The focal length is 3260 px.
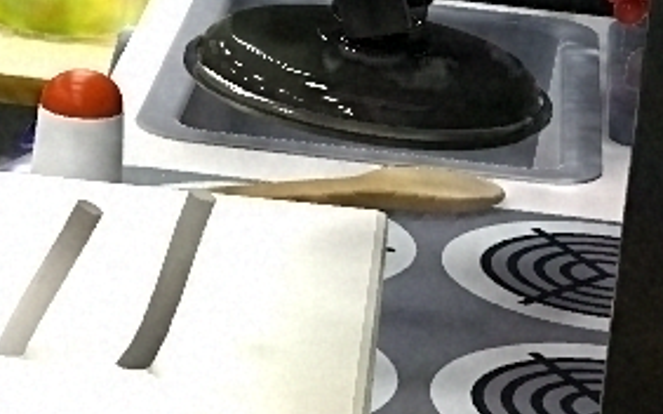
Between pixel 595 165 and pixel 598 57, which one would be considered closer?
pixel 595 165

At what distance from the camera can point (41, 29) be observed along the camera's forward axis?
201.9 cm

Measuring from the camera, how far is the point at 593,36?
1485 millimetres

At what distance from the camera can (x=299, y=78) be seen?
3.391 feet

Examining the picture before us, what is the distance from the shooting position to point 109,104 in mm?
1143

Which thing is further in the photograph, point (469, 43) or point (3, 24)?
point (3, 24)

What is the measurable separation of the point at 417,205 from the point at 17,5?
2.763 ft

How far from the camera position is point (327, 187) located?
1.213 m

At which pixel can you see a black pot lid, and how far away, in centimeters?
(410,95), 103.2 centimeters

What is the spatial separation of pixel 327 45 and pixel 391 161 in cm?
21.5

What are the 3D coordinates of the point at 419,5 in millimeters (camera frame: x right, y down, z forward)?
(29, -66, 1070)

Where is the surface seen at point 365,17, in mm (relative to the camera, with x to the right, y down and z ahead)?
(11, -61, 1055)

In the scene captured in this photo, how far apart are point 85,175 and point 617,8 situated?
26.8cm

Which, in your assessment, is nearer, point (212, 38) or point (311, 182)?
point (212, 38)

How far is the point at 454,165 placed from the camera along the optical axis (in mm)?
1276

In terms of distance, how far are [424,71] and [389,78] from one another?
1.8 centimetres

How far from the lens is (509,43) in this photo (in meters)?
1.500

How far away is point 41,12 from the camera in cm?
201.5
